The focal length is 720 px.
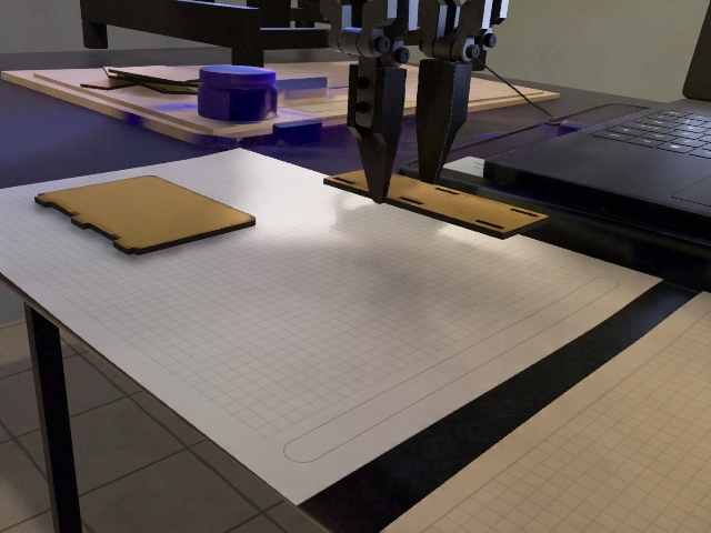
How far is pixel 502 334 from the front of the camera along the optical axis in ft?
0.867

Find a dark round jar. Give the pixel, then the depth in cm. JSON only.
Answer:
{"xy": [250, 103], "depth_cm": 54.5}

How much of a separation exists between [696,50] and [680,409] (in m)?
0.419

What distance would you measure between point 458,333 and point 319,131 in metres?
0.325

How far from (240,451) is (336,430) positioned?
28 mm

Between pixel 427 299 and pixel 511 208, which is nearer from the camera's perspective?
pixel 427 299

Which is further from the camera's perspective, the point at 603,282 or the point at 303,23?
the point at 303,23

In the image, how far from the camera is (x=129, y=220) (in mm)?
348

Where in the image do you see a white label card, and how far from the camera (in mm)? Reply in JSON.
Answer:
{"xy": [472, 162], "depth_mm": 421}

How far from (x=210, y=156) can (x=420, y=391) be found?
31.1 cm

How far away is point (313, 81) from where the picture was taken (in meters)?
0.696

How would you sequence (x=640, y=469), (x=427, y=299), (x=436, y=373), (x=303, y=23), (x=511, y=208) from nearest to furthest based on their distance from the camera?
(x=640, y=469) → (x=436, y=373) → (x=427, y=299) → (x=511, y=208) → (x=303, y=23)

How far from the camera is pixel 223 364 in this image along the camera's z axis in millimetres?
234

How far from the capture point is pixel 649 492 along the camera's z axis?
0.186 m

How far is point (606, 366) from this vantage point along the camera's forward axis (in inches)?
9.71

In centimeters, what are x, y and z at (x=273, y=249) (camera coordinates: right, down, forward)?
(-3.8, -0.8, 33.3)

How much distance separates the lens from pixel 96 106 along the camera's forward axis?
0.623 metres

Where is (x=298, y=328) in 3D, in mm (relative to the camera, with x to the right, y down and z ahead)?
(-21, 22, 261)

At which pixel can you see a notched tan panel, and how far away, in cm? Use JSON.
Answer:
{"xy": [159, 201], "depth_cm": 37.8}

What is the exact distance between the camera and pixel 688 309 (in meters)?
0.291
